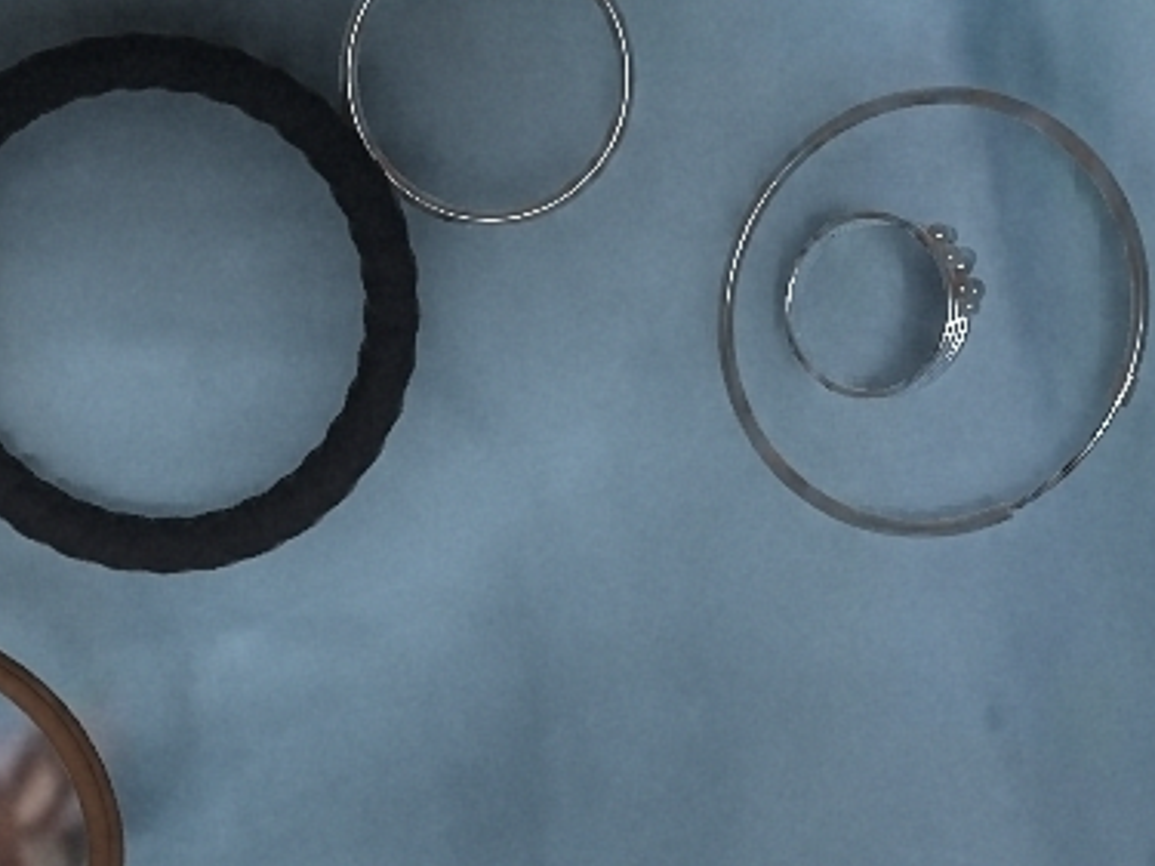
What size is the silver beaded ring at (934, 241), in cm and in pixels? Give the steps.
Actual span ≈ 1.9 cm
Opposite edges: (864, 400), (898, 216)
Apparent span = √((898 - 864)² + (400 - 216)²) = 187 px
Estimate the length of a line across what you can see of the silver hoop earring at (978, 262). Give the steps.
Actual span ≈ 4.6 cm
Opposite edges: (770, 471), (1093, 148)
Apparent span = √((1093 - 770)² + (471 - 148)²) = 457 px
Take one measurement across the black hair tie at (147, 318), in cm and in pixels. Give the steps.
Actual span ≈ 5.5 cm
Opposite edges: (125, 569), (174, 34)
Apparent span = √((174 - 125)² + (569 - 34)²) = 537 px
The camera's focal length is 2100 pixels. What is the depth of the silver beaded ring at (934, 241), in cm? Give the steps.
Depth = focal length · actual span / apparent span = 2100 · 1.9 / 187 = 21.3 cm
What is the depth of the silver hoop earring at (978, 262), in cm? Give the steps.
Depth = focal length · actual span / apparent span = 2100 · 4.6 / 457 = 21.1 cm
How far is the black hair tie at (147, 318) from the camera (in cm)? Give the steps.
Depth = focal length · actual span / apparent span = 2100 · 5.5 / 537 = 21.5 cm
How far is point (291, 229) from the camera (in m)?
0.225
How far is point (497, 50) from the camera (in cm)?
21.8
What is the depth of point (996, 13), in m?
0.212
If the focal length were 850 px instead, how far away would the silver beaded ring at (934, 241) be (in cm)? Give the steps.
Depth = focal length · actual span / apparent span = 850 · 1.9 / 187 = 8.6 cm
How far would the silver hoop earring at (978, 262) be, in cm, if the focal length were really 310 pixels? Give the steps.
Depth = focal length · actual span / apparent span = 310 · 4.6 / 457 = 3.1 cm
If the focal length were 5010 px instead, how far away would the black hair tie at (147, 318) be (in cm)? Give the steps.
Depth = focal length · actual span / apparent span = 5010 · 5.5 / 537 = 51.3 cm
